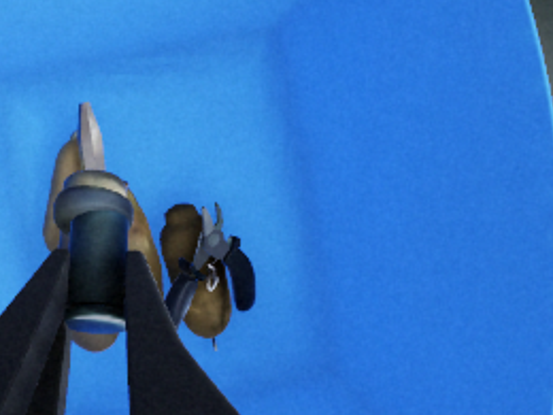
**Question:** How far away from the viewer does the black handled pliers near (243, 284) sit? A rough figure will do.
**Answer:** About 0.26 m from the camera.

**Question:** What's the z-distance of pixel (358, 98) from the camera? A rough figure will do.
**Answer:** Estimated at 0.21 m.

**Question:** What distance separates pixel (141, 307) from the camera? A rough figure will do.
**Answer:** I'd estimate 0.07 m.

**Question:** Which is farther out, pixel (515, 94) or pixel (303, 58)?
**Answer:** Pixel (303, 58), it's more distant.

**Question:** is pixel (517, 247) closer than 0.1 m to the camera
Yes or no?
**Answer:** no

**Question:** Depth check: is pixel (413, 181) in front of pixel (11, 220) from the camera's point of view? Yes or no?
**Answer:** yes

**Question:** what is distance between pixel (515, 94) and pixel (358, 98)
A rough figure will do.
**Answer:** That's roughly 0.09 m.

